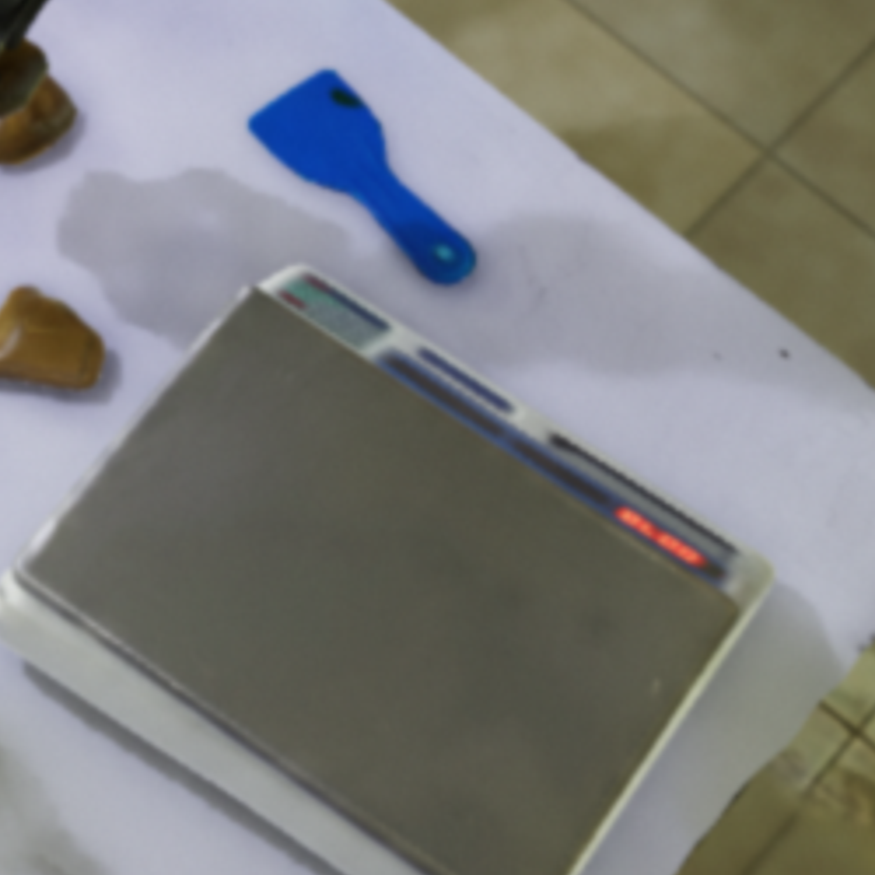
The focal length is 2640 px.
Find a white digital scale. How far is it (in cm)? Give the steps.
Location: (295, 656)
Edges: (124, 427), (643, 776)
Apparent size = √((643 - 124)² + (776 - 427)²) = 625 px
Physical size ≈ 34.4 cm
Distance from the camera = focal length × physical size / apparent size = 2640 × 34.4 / 625 = 145.3 cm
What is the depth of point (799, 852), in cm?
247.6
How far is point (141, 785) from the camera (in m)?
1.525
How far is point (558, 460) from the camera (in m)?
1.570
